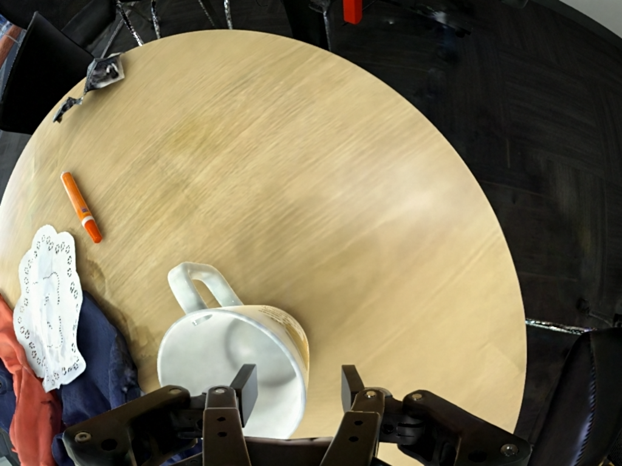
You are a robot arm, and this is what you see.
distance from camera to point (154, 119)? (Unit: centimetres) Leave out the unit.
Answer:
26.6
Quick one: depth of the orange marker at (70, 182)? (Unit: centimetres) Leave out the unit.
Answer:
26.4
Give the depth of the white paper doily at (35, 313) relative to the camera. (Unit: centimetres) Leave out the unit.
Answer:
25.4
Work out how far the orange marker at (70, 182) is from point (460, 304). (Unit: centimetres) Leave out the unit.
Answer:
45.1
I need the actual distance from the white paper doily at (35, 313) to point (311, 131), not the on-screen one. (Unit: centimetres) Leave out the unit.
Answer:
44.3
